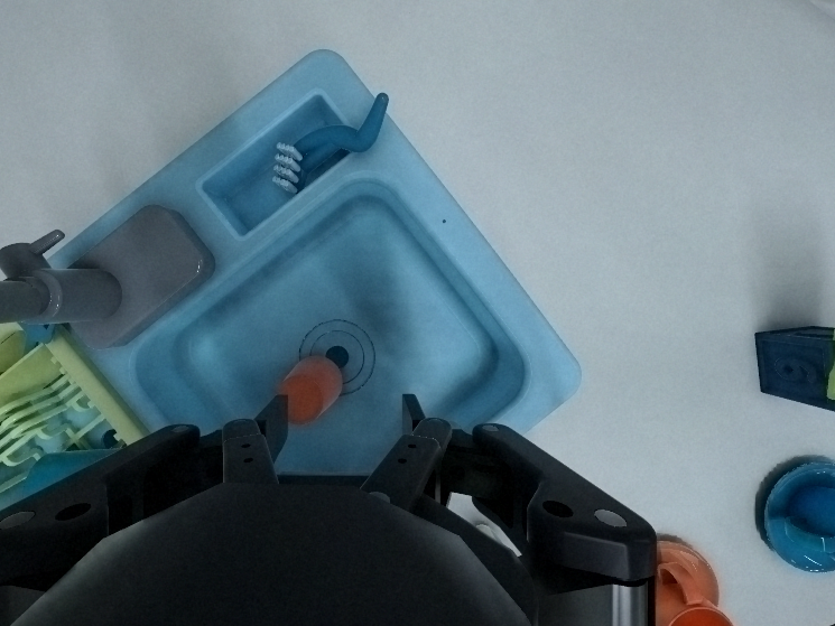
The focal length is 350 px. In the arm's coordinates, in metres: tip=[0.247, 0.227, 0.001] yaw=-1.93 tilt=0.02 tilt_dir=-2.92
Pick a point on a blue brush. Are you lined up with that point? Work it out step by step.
Blue brush: at (319, 151)
Going straight down, the gripper lands at: (353, 366)
Error right in the image ≈ -0.019 m
Error up in the image ≈ 0.144 m
Image right, in the arm's axes = (cos(yaw), sin(yaw)) = (cos(-1.93), sin(-1.93)) = (-0.352, -0.936)
Image up, in the arm's axes = (-sin(yaw), cos(yaw)) = (0.936, -0.352)
Move = error right × image right + error up × image up = -0.019 × (-0.352, -0.936) + 0.144 × (0.936, -0.352) = (0.141, -0.033) m
Goal = tip + move = (0.247, 0.227) + (0.141, -0.033) = (0.388, 0.194) m
Distance to move = √(0.141² + (-0.033)²) = 0.145 m
Lined up (within 0.02 m)? 0.145 ≥ 0.02, so no
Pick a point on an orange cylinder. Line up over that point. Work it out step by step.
Orange cylinder: at (311, 401)
Going straight down, the gripper lands at: (353, 366)
Error right in the image ≈ -0.025 m
Error up in the image ≈ -0.009 m
Image right, in the arm's axes = (cos(yaw), sin(yaw)) = (cos(-1.93), sin(-1.93)) = (-0.352, -0.936)
Image up, in the arm's axes = (-sin(yaw), cos(yaw)) = (0.936, -0.352)
Move = error right × image right + error up × image up = -0.025 × (-0.352, -0.936) + (-0.009) × (0.936, -0.352) = (0.000, 0.027) m
Goal = tip + move = (0.247, 0.227) + (0.000, 0.027) = (0.247, 0.254) m
Distance to move = √(0.000² + 0.027²) = 0.027 m
Lined up before moving (within 0.02 m)? 0.027 ≥ 0.02, so no
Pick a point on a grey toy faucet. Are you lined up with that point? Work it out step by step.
Grey toy faucet: at (140, 268)
Going straight down, the gripper lands at: (353, 366)
Error right in the image ≈ -0.116 m
Error up in the image ≈ 0.073 m
Image right, in the arm's axes = (cos(yaw), sin(yaw)) = (cos(-1.93), sin(-1.93)) = (-0.352, -0.936)
Image up, in the arm's axes = (-sin(yaw), cos(yaw)) = (0.936, -0.352)
Move = error right × image right + error up × image up = -0.116 × (-0.352, -0.936) + 0.073 × (0.936, -0.352) = (0.109, 0.083) m
Goal = tip + move = (0.247, 0.227) + (0.109, 0.083) = (0.356, 0.310) m
Distance to move = √(0.109² + 0.083²) = 0.137 m
Lined up (within 0.02 m)? 0.137 ≥ 0.02, so no
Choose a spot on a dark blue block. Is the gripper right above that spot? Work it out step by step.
Dark blue block: at (784, 357)
Going straight down, the gripper lands at: (353, 366)
Error right in the image ≈ 0.359 m
Error up in the image ≈ 0.003 m
Image right, in the arm's axes = (cos(yaw), sin(yaw)) = (cos(-1.93), sin(-1.93)) = (-0.352, -0.936)
Image up, in the arm's axes = (-sin(yaw), cos(yaw)) = (0.936, -0.352)
Move = error right × image right + error up × image up = 0.359 × (-0.352, -0.936) + 0.003 × (0.936, -0.352) = (-0.124, -0.337) m
Goal = tip + move = (0.247, 0.227) + (-0.124, -0.337) = (0.123, -0.110) m
Distance to move = √((-0.124)² + (-0.337)²) = 0.359 m
Lined up (within 0.02 m)? 0.359 ≥ 0.02, so no
